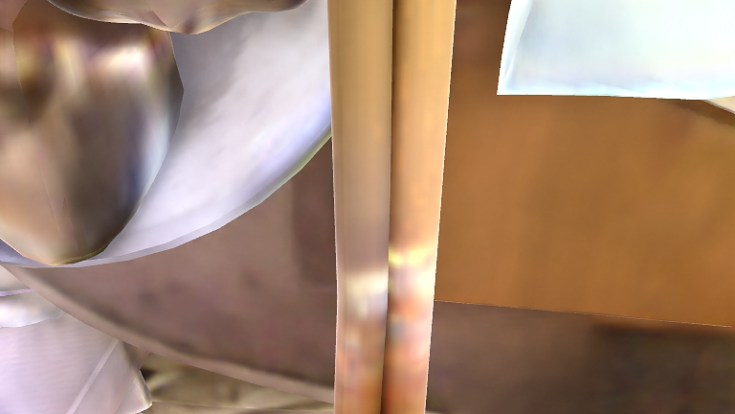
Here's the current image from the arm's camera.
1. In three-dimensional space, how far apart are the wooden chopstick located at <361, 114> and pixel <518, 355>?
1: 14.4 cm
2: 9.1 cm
1: 14.4 cm
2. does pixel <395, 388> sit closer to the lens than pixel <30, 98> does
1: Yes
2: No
1: Yes
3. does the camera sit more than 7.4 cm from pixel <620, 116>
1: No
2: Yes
2: Yes
